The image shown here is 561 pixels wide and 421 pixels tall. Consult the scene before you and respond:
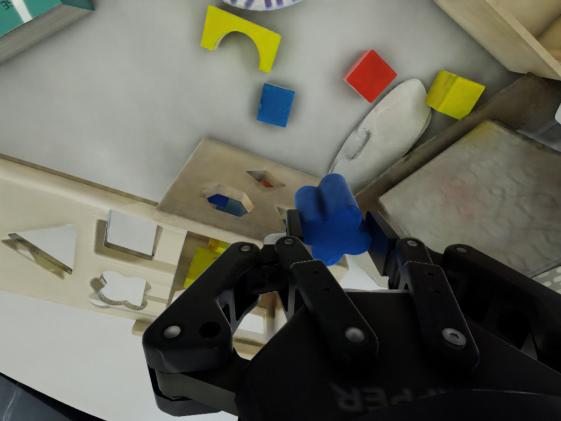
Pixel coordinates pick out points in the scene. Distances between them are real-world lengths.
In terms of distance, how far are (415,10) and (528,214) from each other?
0.613 ft

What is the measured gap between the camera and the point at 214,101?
27.5 centimetres

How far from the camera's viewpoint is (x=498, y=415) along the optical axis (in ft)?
0.12

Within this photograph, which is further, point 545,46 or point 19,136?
point 19,136

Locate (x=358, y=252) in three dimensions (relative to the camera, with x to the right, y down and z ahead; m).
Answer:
(0.045, 0.024, 0.162)

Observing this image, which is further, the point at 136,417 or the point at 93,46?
the point at 136,417

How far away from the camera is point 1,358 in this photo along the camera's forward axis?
0.51 m

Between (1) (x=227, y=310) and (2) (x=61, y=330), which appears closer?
(1) (x=227, y=310)

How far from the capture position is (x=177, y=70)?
260 mm

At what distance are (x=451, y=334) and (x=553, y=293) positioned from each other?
5.1 centimetres

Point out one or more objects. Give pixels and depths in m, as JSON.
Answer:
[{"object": "red block", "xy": [368, 66], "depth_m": 0.231}, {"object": "yellow block", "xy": [266, 49], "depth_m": 0.223}, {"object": "blue block", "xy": [338, 213], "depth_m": 0.147}]

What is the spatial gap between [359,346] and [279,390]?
2.1 cm

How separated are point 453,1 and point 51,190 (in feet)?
1.02

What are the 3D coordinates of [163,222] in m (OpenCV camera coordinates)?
(-0.074, 0.008, 0.178)

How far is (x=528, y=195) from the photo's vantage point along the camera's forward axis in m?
0.17

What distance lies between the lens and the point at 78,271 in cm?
21.6

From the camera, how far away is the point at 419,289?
8.9 cm

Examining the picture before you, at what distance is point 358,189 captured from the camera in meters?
0.32
